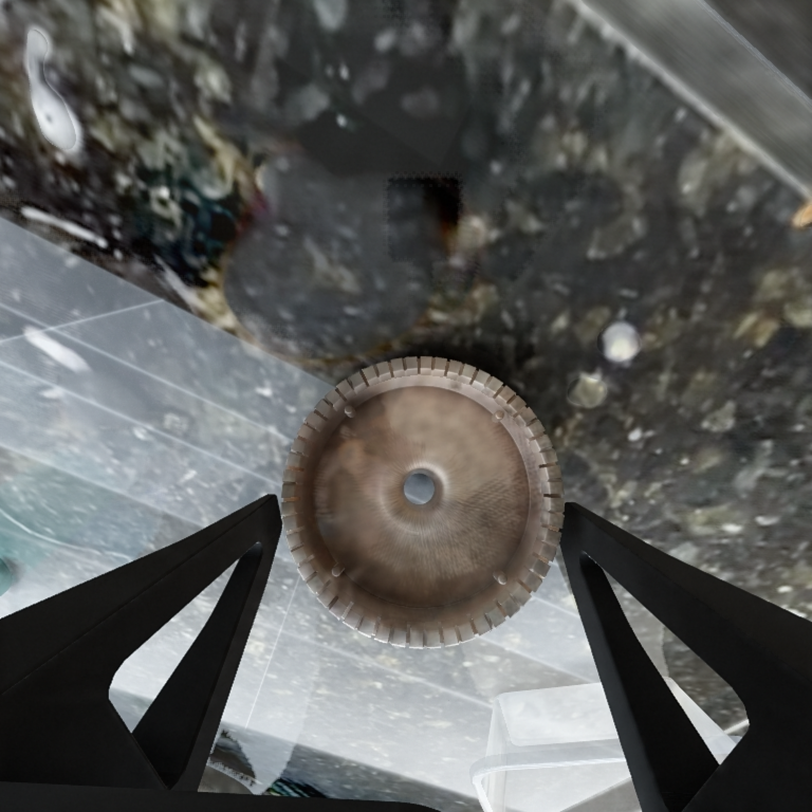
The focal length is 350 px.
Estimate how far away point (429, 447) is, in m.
0.107
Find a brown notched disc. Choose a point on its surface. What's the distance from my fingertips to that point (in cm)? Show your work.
Where the fingertips would meet: pixel (418, 513), depth: about 11.3 cm
Brown notched disc: pixel (394, 574), depth: about 10.0 cm
Ahead = object depth - fingertip depth = 10.0 - 11.3 = -1.3 cm
Right of the fingertips: about -0.7 cm
Down from the fingertips: about 1.3 cm
Straight-line distance = sqrt(ahead^2 + right^2 + down^2) = sqrt((-1.3)^2 + (-0.7)^2 + 1.3^2) = 2.0 cm
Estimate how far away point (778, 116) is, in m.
0.081
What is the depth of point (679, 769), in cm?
7.1
